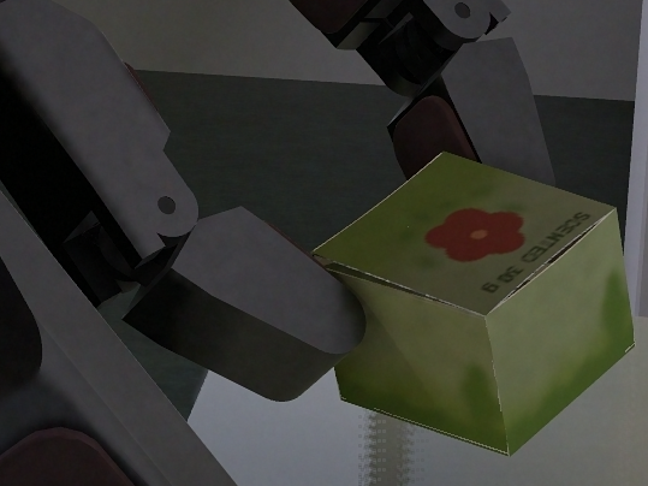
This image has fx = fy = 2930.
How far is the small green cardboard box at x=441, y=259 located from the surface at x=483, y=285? 1.8 cm.
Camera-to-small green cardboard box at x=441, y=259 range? 74.9 cm.
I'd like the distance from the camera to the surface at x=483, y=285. 73.6 cm.
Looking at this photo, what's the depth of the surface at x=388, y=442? 92.6 cm.
